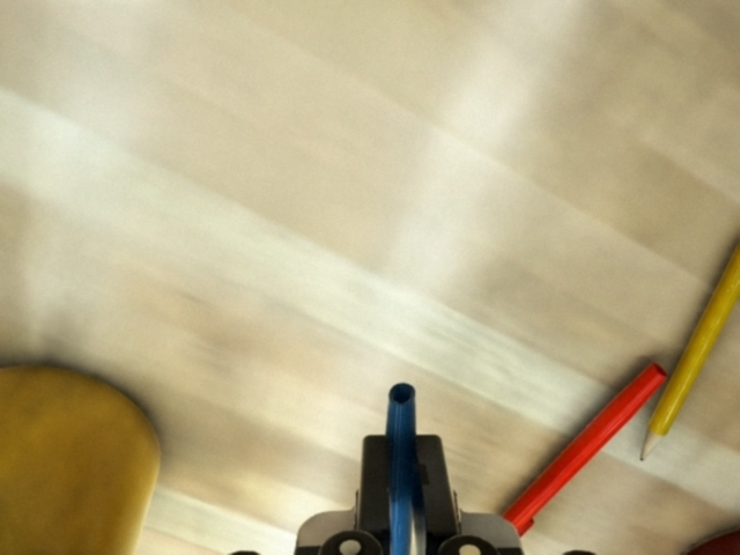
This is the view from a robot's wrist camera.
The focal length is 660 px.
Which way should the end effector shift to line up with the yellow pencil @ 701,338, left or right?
From what I can see, right.
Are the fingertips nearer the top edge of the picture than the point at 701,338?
No.
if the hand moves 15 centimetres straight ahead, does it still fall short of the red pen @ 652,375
no
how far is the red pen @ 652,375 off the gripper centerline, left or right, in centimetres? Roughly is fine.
Maybe 9 centimetres right.
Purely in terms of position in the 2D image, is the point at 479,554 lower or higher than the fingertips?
In the 2D image, the point at 479,554 appears lower than the fingertips.
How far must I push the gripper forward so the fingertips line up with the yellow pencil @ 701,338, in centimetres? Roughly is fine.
Still 6 centimetres.
